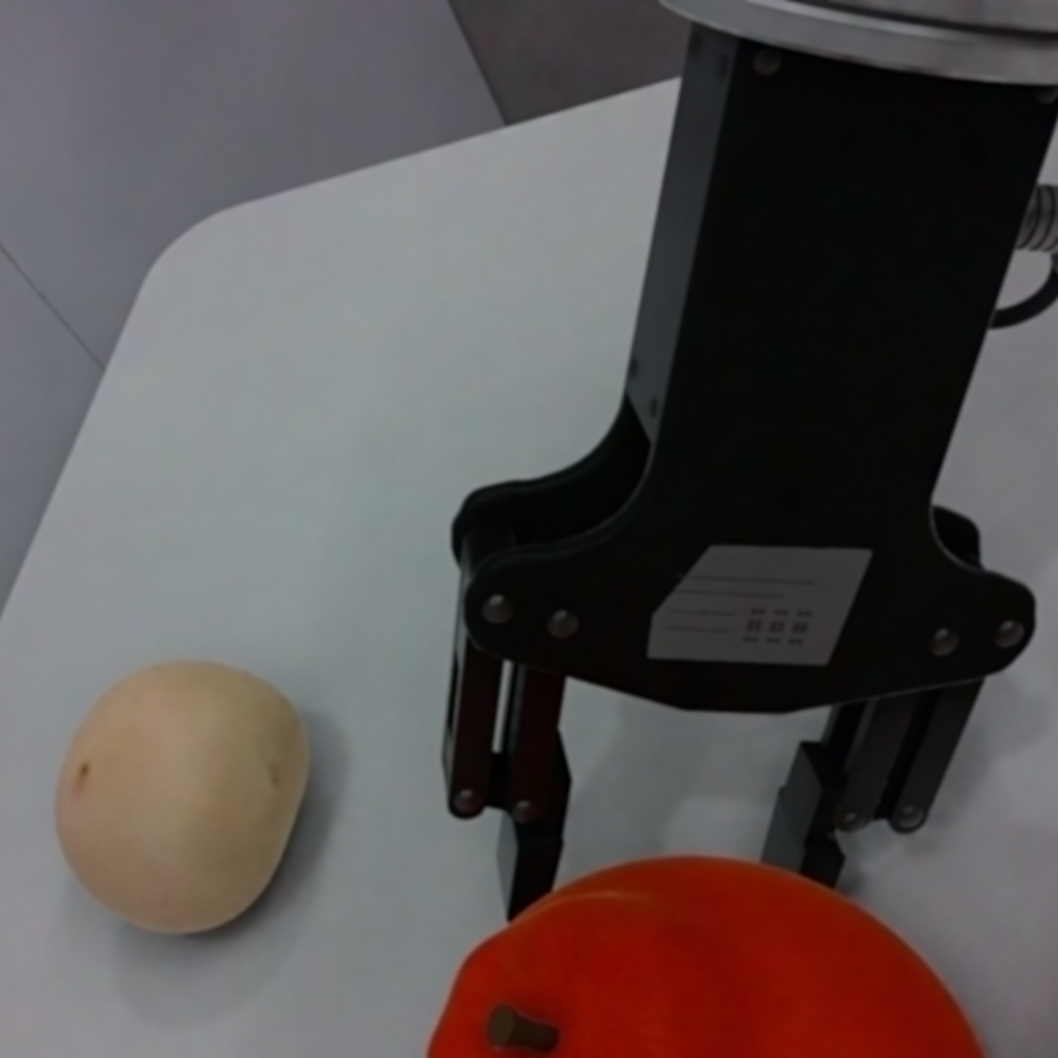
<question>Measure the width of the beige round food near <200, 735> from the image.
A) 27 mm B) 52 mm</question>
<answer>B) 52 mm</answer>
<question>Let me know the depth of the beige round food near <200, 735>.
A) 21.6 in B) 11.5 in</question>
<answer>B) 11.5 in</answer>
